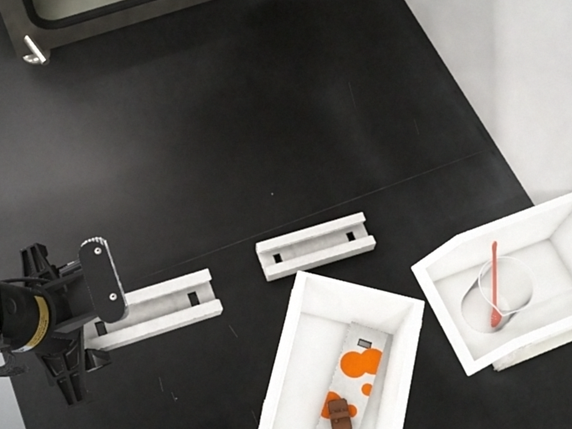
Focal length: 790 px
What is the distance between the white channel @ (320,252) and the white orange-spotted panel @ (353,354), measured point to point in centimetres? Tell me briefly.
Estimated: 14.3 cm.

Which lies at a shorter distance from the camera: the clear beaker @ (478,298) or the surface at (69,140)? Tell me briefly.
The clear beaker @ (478,298) is nearer.

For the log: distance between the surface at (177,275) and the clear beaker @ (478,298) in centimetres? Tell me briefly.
Somewhere around 38.0 cm.

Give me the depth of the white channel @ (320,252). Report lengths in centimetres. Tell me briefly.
The camera is 103.7 cm from the white channel @ (320,252).

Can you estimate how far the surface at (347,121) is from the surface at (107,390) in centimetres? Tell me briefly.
About 50.6 cm, straight-line.

